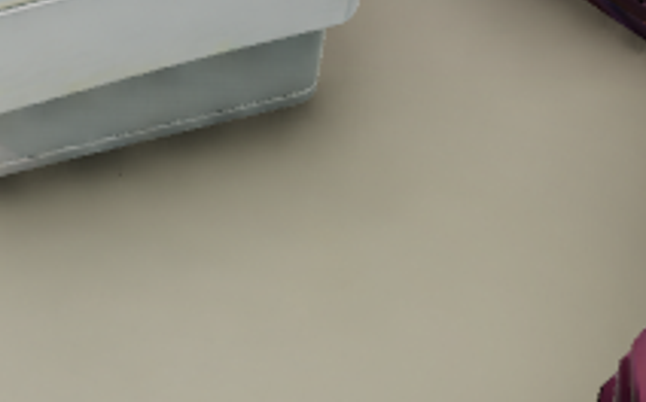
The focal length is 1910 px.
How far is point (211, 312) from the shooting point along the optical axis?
0.938 ft

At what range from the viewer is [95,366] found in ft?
0.907

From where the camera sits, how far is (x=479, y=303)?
29.2 cm

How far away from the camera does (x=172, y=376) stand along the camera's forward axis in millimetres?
276

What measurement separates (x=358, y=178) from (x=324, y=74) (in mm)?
26

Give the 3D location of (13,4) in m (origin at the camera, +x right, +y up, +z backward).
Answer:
(-0.044, 0.028, -0.271)

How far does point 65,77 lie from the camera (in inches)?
11.19

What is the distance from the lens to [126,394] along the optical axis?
0.273 meters

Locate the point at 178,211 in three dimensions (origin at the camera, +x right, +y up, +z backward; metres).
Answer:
(-0.023, -0.002, -0.301)

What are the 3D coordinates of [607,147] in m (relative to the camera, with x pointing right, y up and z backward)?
(0.047, 0.009, -0.320)

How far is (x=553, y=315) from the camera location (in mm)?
291

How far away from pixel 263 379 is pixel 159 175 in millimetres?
46

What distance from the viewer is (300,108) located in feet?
1.053

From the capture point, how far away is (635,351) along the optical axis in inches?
9.11
